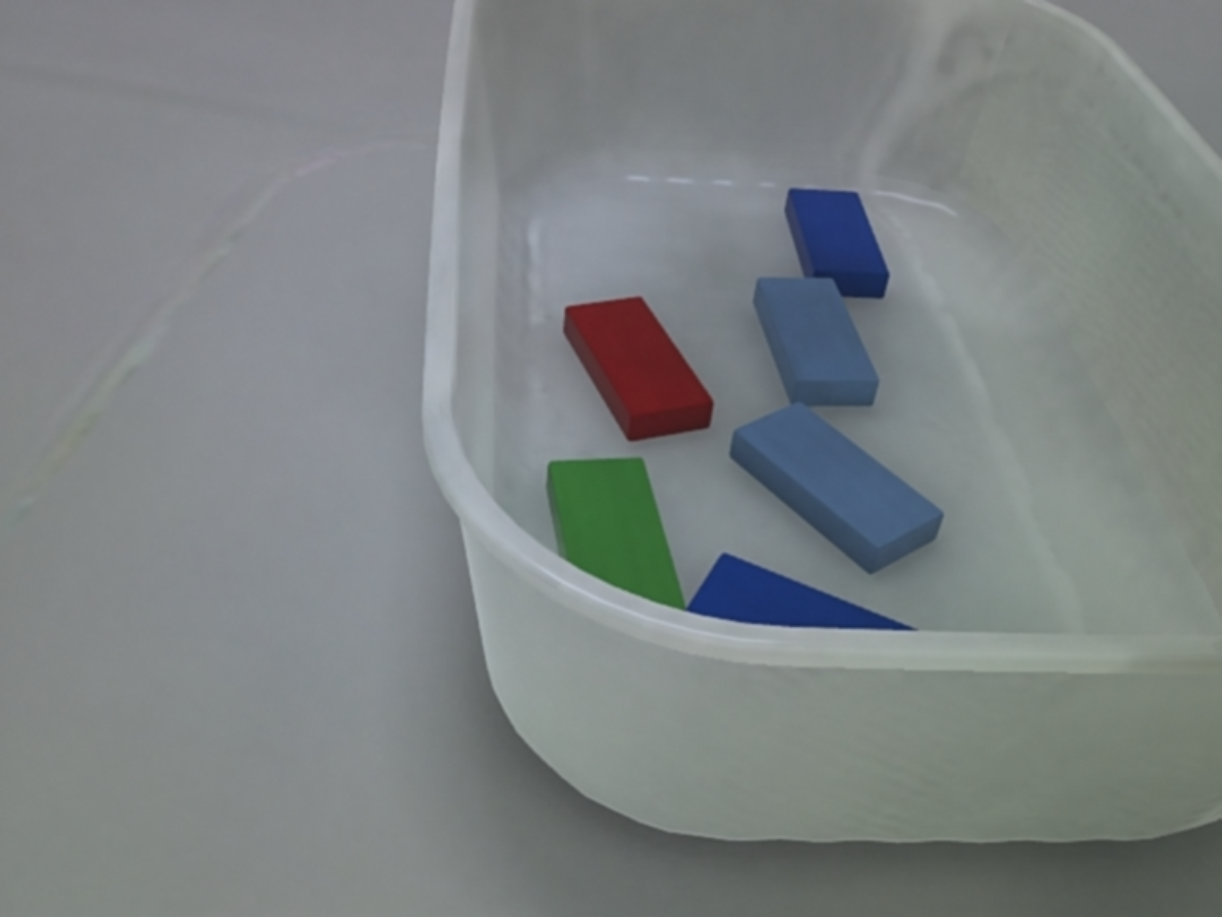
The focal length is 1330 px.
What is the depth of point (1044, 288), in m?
0.34
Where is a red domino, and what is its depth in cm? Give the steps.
Position in the image: (634, 341)
Endpoints: (598, 390), (674, 345)
Apparent size = sqrt((674 - 598)**2 + (390 - 345)**2) = 88 px
Real size ~ 2.1 cm
Distance = focal length * real size / apparent size = 1330 * 2.1 / 88 = 31.7 cm
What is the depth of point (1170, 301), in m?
0.28
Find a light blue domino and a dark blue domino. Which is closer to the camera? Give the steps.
Light blue domino: at (828, 349), depth ~ 30.3 cm
Dark blue domino: at (848, 258), depth ~ 33.5 cm
Compare the depths: 30.3 < 33.5
Closer to the camera: light blue domino
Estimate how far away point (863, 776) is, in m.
0.19
